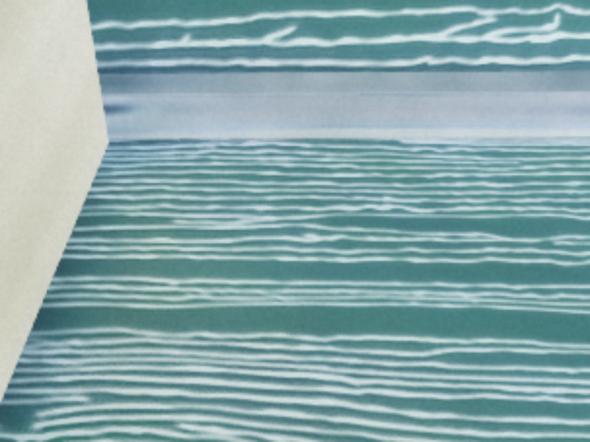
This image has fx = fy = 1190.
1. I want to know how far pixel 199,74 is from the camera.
Around 81.9 cm.
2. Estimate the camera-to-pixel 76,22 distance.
Around 69.7 cm.
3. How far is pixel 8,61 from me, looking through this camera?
Around 57.4 cm.
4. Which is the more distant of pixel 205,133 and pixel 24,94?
Pixel 205,133.
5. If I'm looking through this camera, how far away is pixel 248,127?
Around 80.4 cm.
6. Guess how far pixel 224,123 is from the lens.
Around 80.4 cm.
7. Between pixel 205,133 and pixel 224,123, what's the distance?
Around 1.6 cm.
